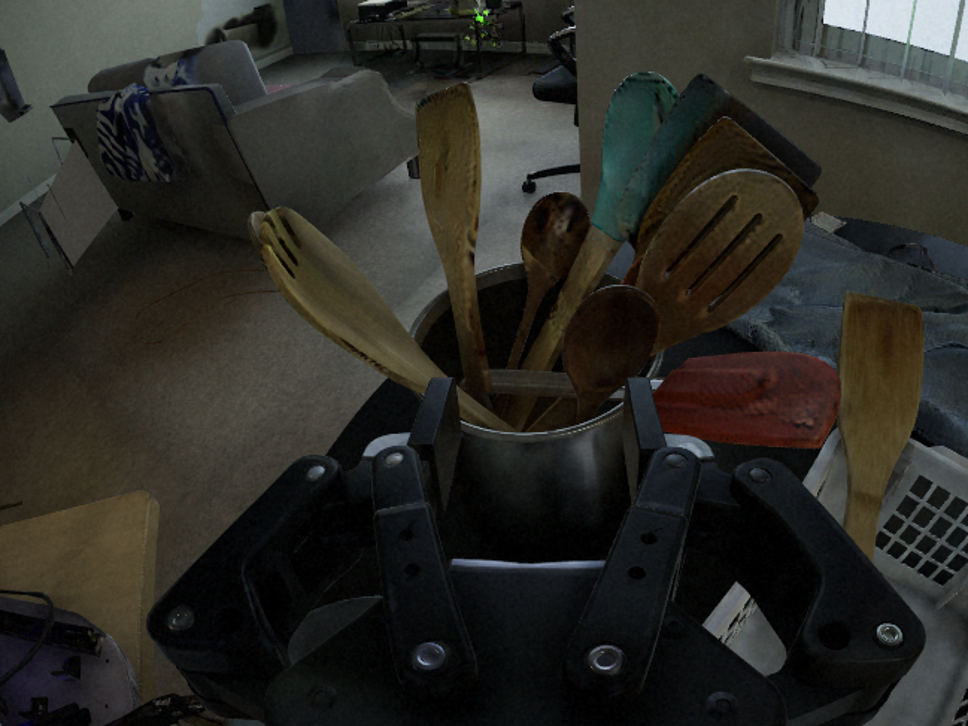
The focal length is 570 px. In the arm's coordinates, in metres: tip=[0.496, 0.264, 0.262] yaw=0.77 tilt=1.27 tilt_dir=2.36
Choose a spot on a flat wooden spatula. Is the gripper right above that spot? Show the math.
Flat wooden spatula: pixel (448, 152)
Going straight down, the gripper lands at: (566, 640)
Offset right in the image ≈ -0.061 m
Offset up in the image ≈ 0.193 m
Image right, in the arm's axes = (cos(yaw), sin(yaw)) = (cos(0.77), sin(0.77)) = (0.718, 0.696)
Image up, in the arm's axes = (-sin(yaw), cos(yaw)) = (-0.696, 0.718)
Move = offset right * image right + offset up * image up = -0.061 * (0.718, 0.696) + 0.193 * (-0.696, 0.718) = (-0.178, 0.096) m
Goal = tip + move = (0.496, 0.264) + (-0.178, 0.096) = (0.318, 0.360) m
Distance to move = sqrt((-0.178)^2 + 0.096^2) = 0.202 m
Lined up (within 0.02 m)? 0.202 >= 0.02, so no
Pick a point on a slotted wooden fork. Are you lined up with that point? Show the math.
Slotted wooden fork: pixel (312, 258)
Going straight down, the gripper lands at: (566, 640)
Offset right in the image ≈ -0.101 m
Offset up in the image ≈ 0.076 m
Image right, in the arm's axes = (cos(yaw), sin(yaw)) = (cos(0.77), sin(0.77)) = (0.718, 0.696)
Image up, in the arm's axes = (-sin(yaw), cos(yaw)) = (-0.696, 0.718)
Move = offset right * image right + offset up * image up = -0.101 * (0.718, 0.696) + 0.076 * (-0.696, 0.718) = (-0.125, -0.016) m
Goal = tip + move = (0.496, 0.264) + (-0.125, -0.016) = (0.371, 0.248) m
Distance to move = sqrt((-0.125)^2 + (-0.016)^2) = 0.126 m
Lined up (within 0.02 m)? 0.126 >= 0.02, so no
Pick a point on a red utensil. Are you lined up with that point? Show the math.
Red utensil: pixel (768, 400)
Going straight down, the gripper lands at: (566, 640)
Offset right in the image ≈ 0.084 m
Offset up in the image ≈ 0.025 m
Image right, in the arm's axes = (cos(yaw), sin(yaw)) = (cos(0.77), sin(0.77)) = (0.718, 0.696)
Image up, in the arm's axes = (-sin(yaw), cos(yaw)) = (-0.696, 0.718)
Move = offset right * image right + offset up * image up = 0.084 * (0.718, 0.696) + 0.025 * (-0.696, 0.718) = (0.043, 0.076) m
Goal = tip + move = (0.496, 0.264) + (0.043, 0.076) = (0.539, 0.340) m
Distance to move = sqrt(0.043^2 + 0.076^2) = 0.087 m
Lined up (within 0.02 m)? 0.087 >= 0.02, so no
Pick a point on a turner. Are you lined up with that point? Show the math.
Turner: pixel (698, 97)
Going straight down, the gripper lands at: (566, 640)
Offset right in the image ≈ 0.075 m
Offset up in the image ≈ 0.159 m
Image right, in the arm's axes = (cos(yaw), sin(yaw)) = (cos(0.77), sin(0.77)) = (0.718, 0.696)
Image up, in the arm's axes = (-sin(yaw), cos(yaw)) = (-0.696, 0.718)
Move = offset right * image right + offset up * image up = 0.075 * (0.718, 0.696) + 0.159 * (-0.696, 0.718) = (-0.057, 0.166) m
Goal = tip + move = (0.496, 0.264) + (-0.057, 0.166) = (0.439, 0.430) m
Distance to move = sqrt((-0.057)^2 + 0.166^2) = 0.176 m
Lined up (within 0.02 m)? 0.176 >= 0.02, so no
